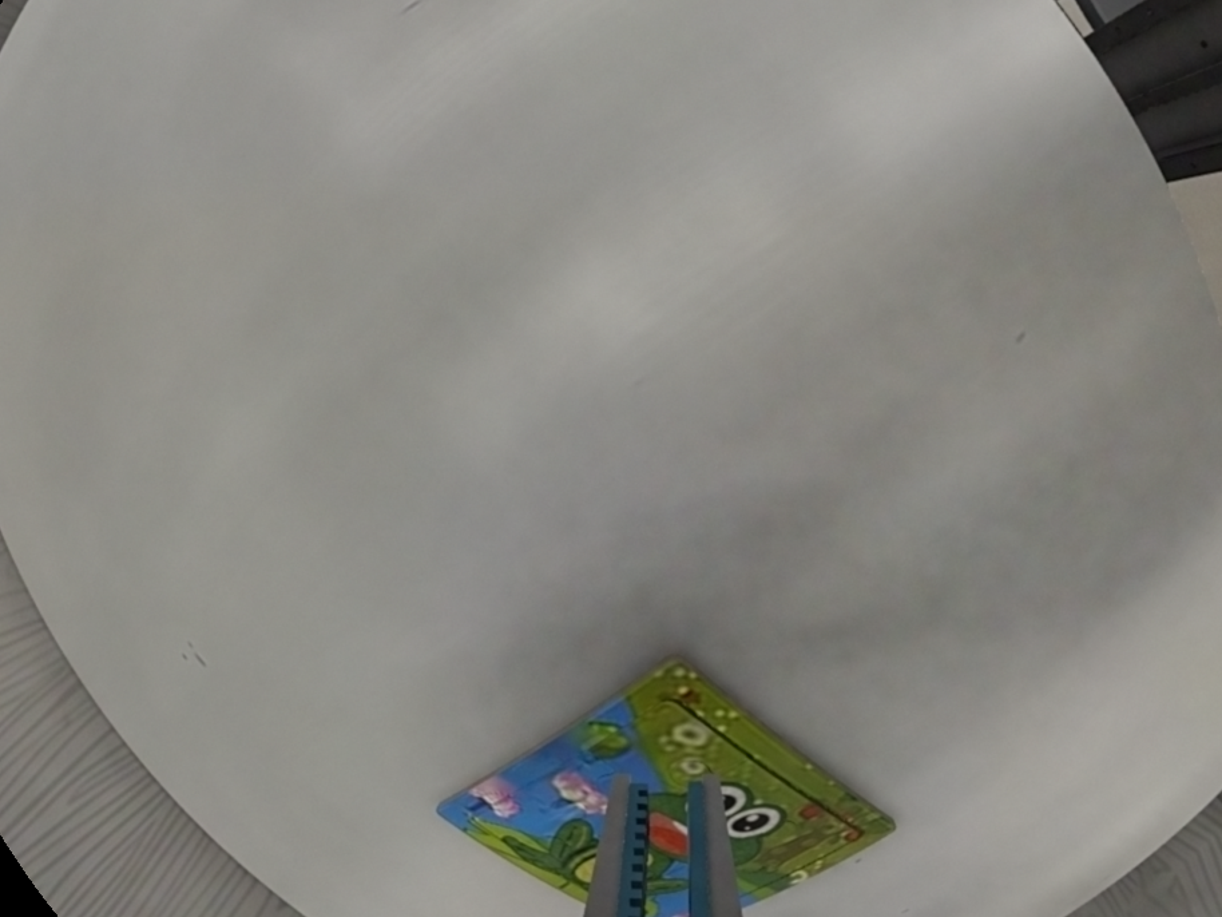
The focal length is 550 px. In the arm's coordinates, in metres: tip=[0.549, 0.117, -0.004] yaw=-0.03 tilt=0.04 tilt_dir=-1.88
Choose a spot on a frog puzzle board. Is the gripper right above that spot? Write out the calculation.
Frog puzzle board: pixel (630, 698)
Spot straight below the gripper: (672, 635)
Gap right in the picture ≈ -0.013 m
Gap up in the picture ≈ -0.024 m
Picture right, in the arm's axes = (cos(yaw), sin(yaw)) = (cos(-0.03), sin(-0.03)) = (1.000, -0.030)
Picture up, in the arm's axes = (-sin(yaw), cos(yaw)) = (0.030, 1.000)
Move = gap right × picture right + gap up × picture up = -0.013 × (1.000, -0.030) + (-0.024) × (0.030, 1.000) = (-0.014, -0.024) m
Target = tip + move = (0.549, 0.117) + (-0.014, -0.024) = (0.535, 0.093) m
Length of the move = √((-0.014)² + (-0.024)²) = 0.028 m
Lined up (within 0.02 m)? 0.028 ≥ 0.02, so no
